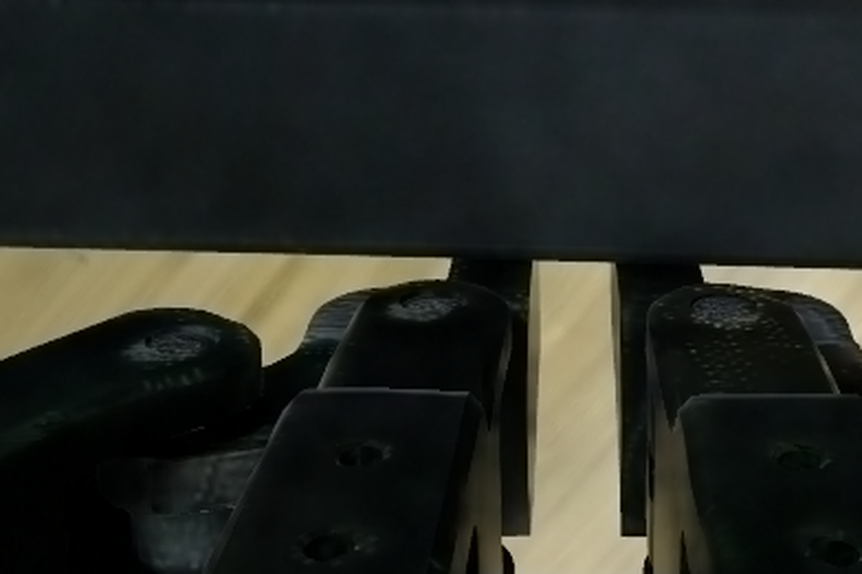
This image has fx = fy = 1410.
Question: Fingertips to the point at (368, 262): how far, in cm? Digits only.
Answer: 24

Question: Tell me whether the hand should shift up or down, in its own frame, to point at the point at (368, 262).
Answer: down

